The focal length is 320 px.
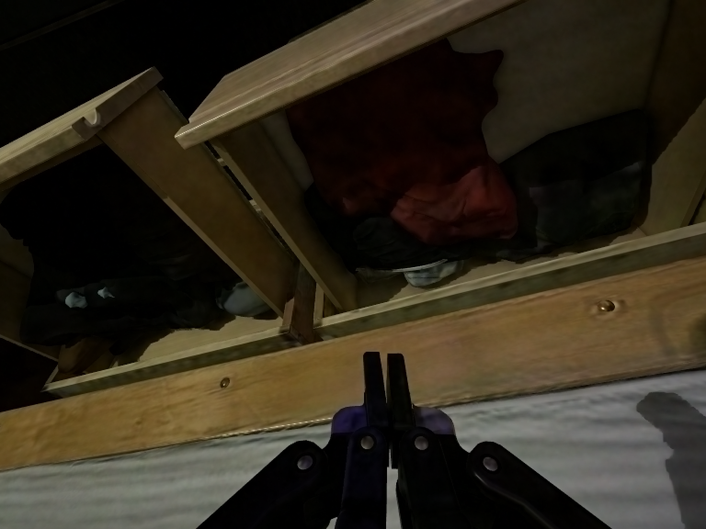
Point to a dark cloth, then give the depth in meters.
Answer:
[563, 196], 0.512 meters

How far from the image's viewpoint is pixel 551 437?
30.1 cm

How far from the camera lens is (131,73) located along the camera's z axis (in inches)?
37.43

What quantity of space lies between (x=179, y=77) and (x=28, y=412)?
91.0 centimetres

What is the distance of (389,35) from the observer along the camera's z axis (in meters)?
0.277

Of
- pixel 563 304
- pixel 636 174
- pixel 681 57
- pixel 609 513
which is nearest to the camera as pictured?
pixel 609 513

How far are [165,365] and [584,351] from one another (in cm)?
71.8

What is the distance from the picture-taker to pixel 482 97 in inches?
17.63

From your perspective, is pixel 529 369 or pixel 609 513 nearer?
pixel 609 513

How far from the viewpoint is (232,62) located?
3.057ft

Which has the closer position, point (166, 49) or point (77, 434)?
point (77, 434)

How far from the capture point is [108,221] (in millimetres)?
590

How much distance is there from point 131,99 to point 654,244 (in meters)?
0.720

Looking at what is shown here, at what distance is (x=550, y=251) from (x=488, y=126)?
26.2 cm

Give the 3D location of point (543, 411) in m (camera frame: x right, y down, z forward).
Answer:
(0.192, 0.149, 0.317)

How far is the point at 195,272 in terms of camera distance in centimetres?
63.1

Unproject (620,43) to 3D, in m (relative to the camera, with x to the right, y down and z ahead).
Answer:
(0.365, -0.301, 0.426)

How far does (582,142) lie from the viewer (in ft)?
1.640
